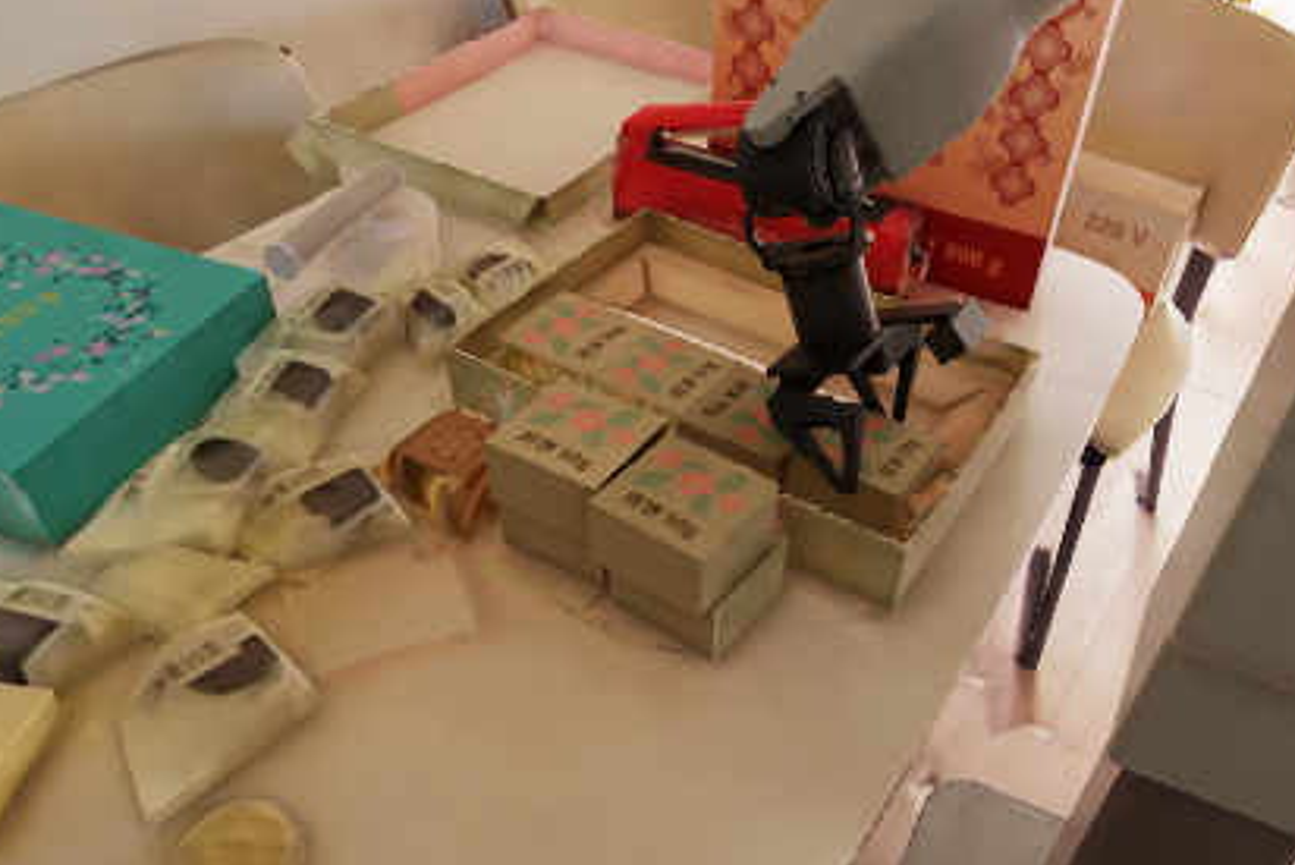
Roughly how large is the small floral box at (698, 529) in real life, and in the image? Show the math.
Real size ≈ 10.5 cm
Opposite edges: (611, 481), (753, 559)
Apparent size = sqrt((753 - 611)^2 + (559 - 481)^2) = 162 px
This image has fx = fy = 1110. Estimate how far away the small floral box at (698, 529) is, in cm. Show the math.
Depth = focal length * real size / apparent size = 1110 * 10.5 / 162 = 71.9 cm
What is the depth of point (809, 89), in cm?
67.4
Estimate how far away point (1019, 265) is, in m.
1.046
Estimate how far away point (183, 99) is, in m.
1.123
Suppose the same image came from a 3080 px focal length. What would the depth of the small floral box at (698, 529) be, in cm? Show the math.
Depth = focal length * real size / apparent size = 3080 * 10.5 / 162 = 199.6 cm
